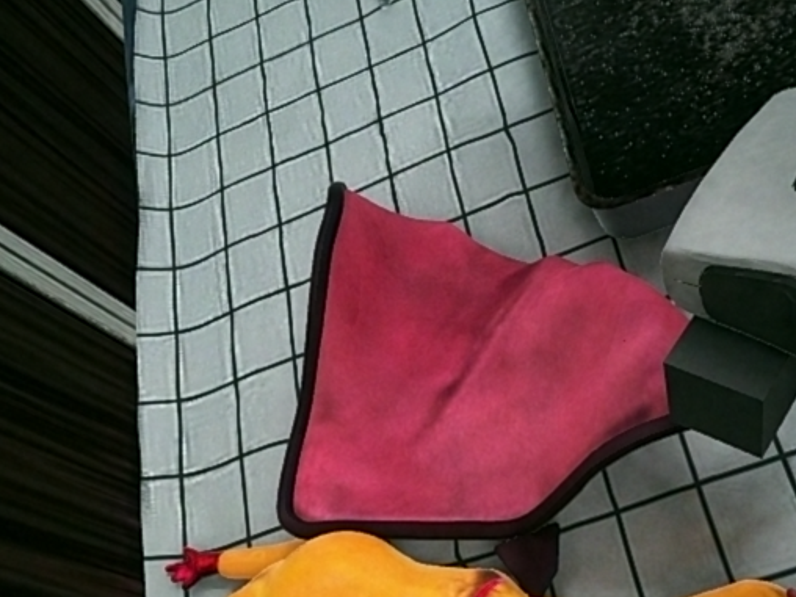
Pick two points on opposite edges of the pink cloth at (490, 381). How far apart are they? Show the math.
Actual size ~ 14.1 cm
Opposite edges: (449, 540), (521, 262)
Size in the image = sqrt((521 - 449)**2 + (540 - 262)**2) = 287 px
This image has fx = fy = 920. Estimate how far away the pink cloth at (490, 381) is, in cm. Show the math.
Depth = focal length * actual size / size in the image = 920 * 14.1 / 287 = 45.2 cm
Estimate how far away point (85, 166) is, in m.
1.066
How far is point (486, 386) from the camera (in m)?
0.426
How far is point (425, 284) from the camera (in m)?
0.494
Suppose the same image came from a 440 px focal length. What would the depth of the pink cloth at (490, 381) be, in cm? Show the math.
Depth = focal length * actual size / size in the image = 440 * 14.1 / 287 = 21.6 cm
